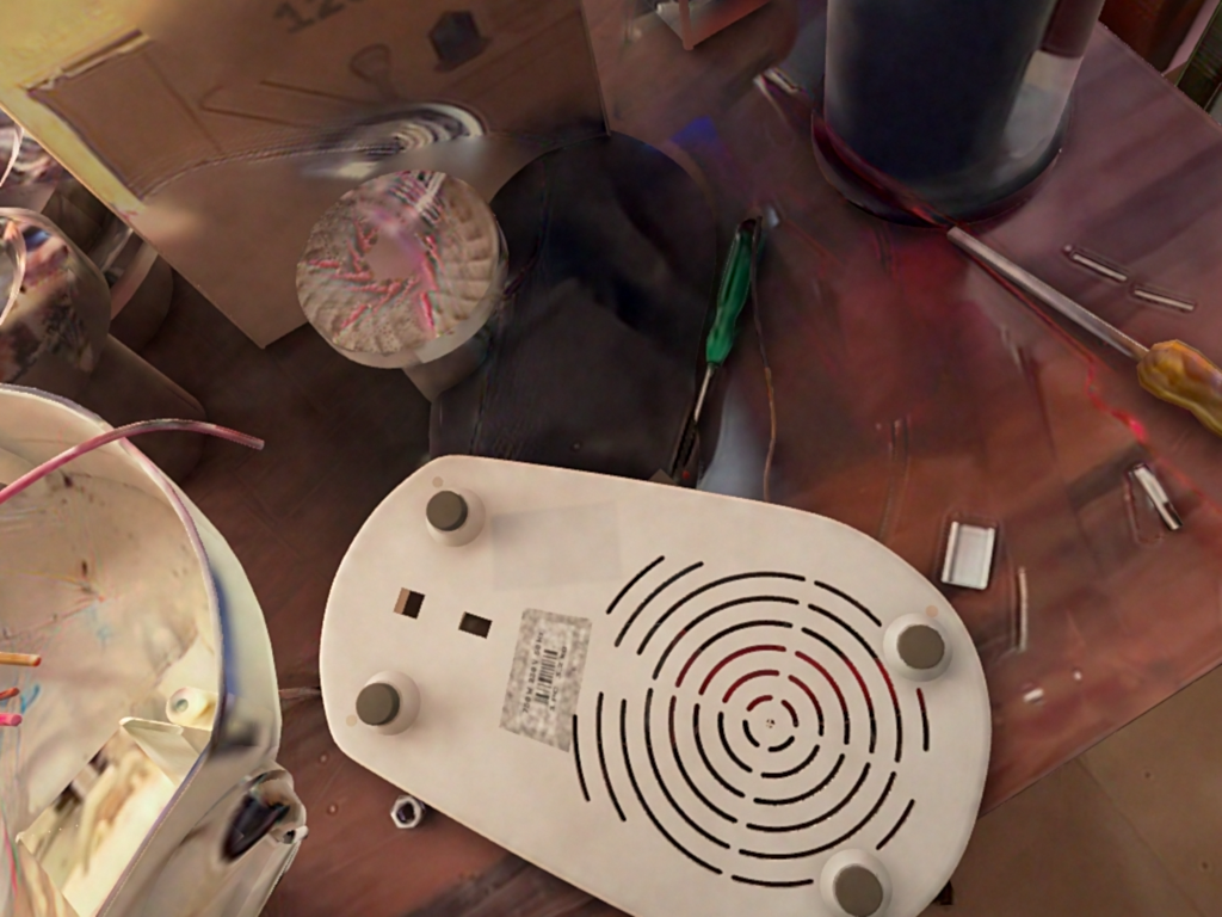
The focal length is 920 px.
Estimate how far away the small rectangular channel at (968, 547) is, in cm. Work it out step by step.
Physical size ≈ 2.7 cm
Opposite edges: (963, 586), (972, 525)
Size in pixels = sqrt((972 - 963)^2 + (586 - 525)^2) = 62 px
Depth = focal length * physical size / size in pixels = 920 * 2.7 / 62 = 40.1 cm
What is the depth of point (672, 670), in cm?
37.6
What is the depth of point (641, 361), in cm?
42.0
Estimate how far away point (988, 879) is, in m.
0.993
